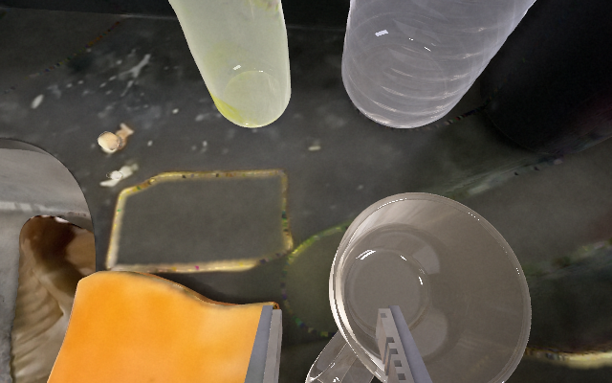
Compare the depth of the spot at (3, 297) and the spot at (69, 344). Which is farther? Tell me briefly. The spot at (3, 297) is the more distant one.
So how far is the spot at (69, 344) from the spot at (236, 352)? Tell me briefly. 9.2 cm
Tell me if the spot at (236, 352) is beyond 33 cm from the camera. No
